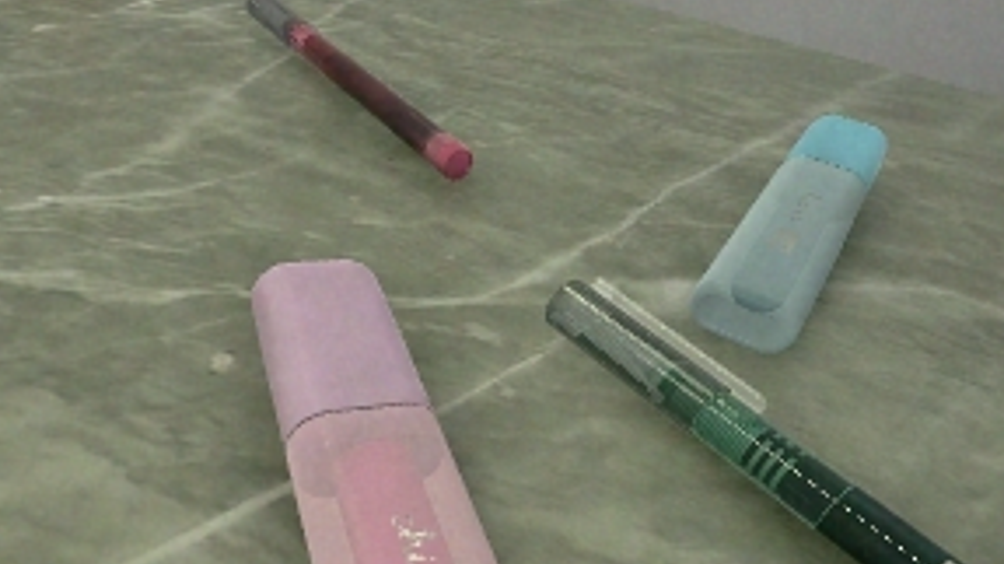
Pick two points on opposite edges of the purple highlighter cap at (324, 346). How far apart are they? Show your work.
Real size ≈ 2.3 cm
Opposite edges: (263, 362), (398, 327)
Size in pixels = √((398 − 263)² + (362 − 327)²) = 139 px
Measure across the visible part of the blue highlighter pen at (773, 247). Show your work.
Real size ≈ 2.3 cm
Opposite edges: (735, 228), (828, 274)
Size in pixels = √((828 − 735)² + (274 − 228)²) = 104 px
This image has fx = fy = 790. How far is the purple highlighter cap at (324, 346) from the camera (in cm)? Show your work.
Distance = focal length × real size / size in pixels = 790 × 2.3 / 139 = 13.1 cm
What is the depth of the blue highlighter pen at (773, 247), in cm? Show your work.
Distance = focal length × real size / size in pixels = 790 × 2.3 / 104 = 17.5 cm
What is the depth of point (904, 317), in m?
0.20
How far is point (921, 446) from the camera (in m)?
0.16
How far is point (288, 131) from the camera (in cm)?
23.3
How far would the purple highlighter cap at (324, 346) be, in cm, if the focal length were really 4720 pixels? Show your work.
Distance = focal length × real size / size in pixels = 4720 × 2.3 / 139 = 78.1 cm
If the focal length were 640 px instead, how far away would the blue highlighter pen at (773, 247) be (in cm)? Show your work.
Distance = focal length × real size / size in pixels = 640 × 2.3 / 104 = 14.2 cm
